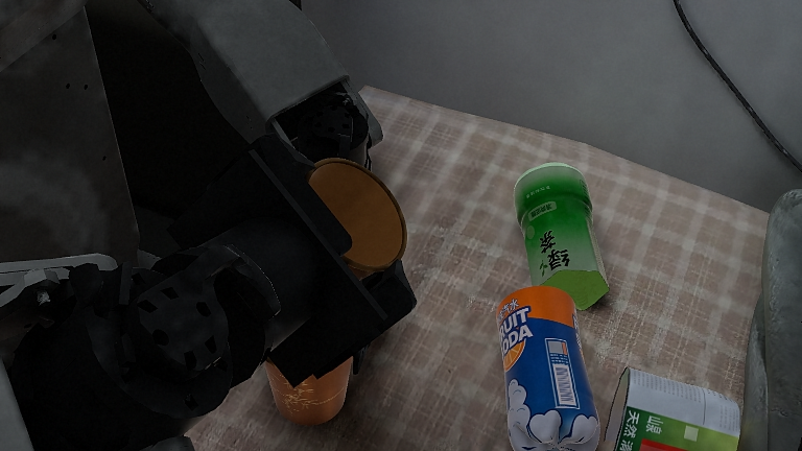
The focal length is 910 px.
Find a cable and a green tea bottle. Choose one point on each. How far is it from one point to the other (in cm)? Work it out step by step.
Cable: pixel (691, 31), depth ≈ 83.7 cm
Green tea bottle: pixel (580, 271), depth ≈ 79.8 cm
Offset in the image plane ≈ 24.4 cm
Depth offset = 83.7 − 79.8 = 3.9 cm
Total distance = √(offset in the image plane² + depth offset²) = √(24.4² + 3.9²) = 24.7 cm
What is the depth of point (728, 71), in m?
0.859
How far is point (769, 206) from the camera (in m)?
0.936
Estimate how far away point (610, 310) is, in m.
0.779
